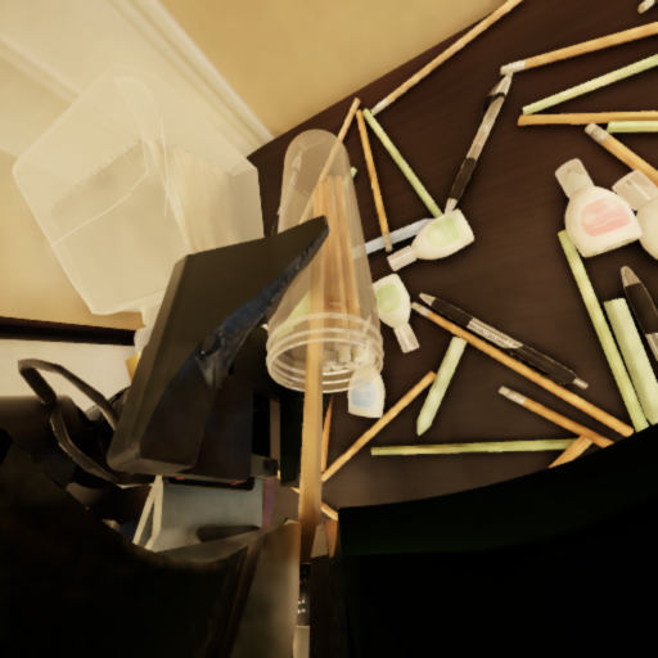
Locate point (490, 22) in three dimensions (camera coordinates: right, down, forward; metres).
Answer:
(0.161, -0.305, 0.274)

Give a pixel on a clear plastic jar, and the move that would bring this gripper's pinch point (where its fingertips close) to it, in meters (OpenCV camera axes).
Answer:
[337, 301], offset (0.009, -0.069, 0.032)

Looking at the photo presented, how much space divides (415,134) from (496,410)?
0.972 feet

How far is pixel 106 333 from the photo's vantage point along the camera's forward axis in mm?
429

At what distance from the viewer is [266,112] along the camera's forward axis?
1.212 feet

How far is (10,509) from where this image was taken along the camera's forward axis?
1.1 cm

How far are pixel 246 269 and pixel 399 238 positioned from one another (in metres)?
0.207

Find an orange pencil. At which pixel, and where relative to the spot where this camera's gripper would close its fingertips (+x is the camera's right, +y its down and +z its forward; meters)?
(576,399), offset (0.199, -0.002, 0.131)

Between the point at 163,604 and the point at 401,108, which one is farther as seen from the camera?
the point at 401,108

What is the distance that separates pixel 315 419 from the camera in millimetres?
103

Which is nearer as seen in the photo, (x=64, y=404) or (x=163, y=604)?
(x=163, y=604)

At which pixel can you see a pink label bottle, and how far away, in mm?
(609, 217), 207 mm

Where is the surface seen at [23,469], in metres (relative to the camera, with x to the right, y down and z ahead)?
(-0.013, 0.006, 0.012)

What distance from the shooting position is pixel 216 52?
0.298 metres

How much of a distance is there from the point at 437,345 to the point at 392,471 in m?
0.134

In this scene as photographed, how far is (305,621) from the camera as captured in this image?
0.072 metres

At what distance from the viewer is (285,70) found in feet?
1.055

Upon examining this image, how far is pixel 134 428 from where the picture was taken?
3.43 inches

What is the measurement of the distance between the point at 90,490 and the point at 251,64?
43.2 cm

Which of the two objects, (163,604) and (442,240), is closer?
(163,604)
